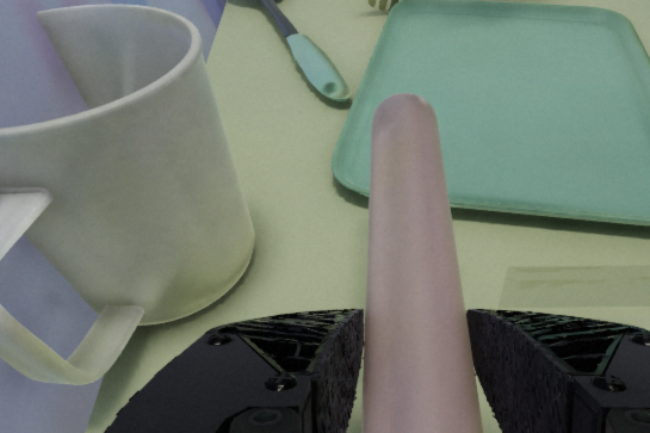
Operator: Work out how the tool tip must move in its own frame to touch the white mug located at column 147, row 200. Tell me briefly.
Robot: Shift 9.3 cm left, 3.8 cm up and 2.4 cm forward.
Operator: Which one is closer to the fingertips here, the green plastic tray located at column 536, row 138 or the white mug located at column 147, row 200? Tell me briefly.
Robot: The closer one is the white mug.
